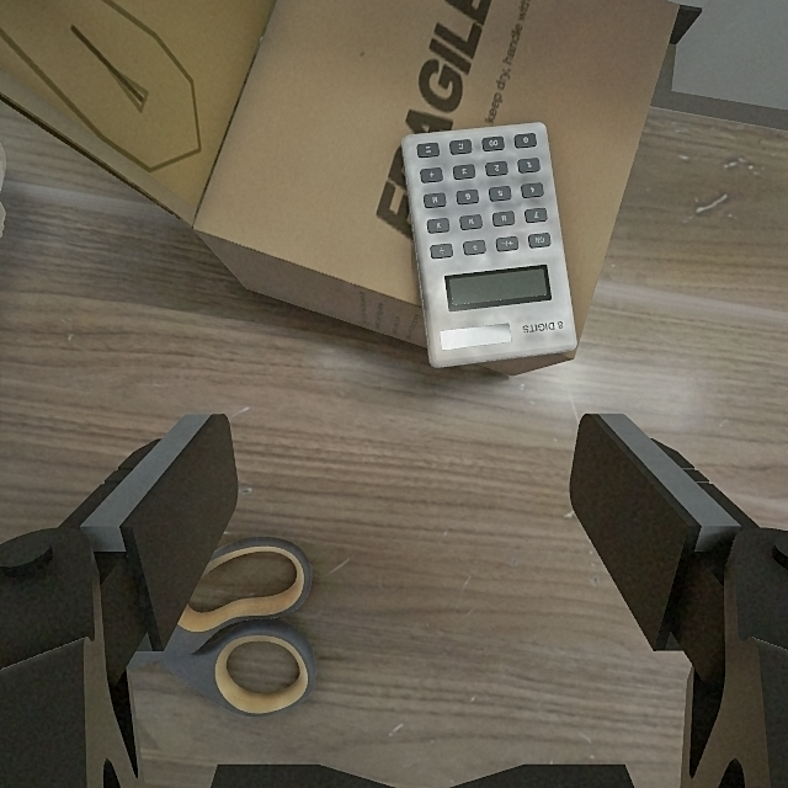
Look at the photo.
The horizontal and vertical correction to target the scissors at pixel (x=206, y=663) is 9 centimetres left and 17 centimetres down.
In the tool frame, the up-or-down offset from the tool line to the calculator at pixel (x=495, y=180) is 5 centimetres up.
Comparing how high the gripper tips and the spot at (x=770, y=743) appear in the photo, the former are higher.
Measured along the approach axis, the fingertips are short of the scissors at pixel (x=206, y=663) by 8 centimetres.
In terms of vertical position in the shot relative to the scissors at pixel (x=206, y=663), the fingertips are further up.
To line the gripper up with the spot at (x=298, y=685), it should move 5 centimetres left and 18 centimetres down.
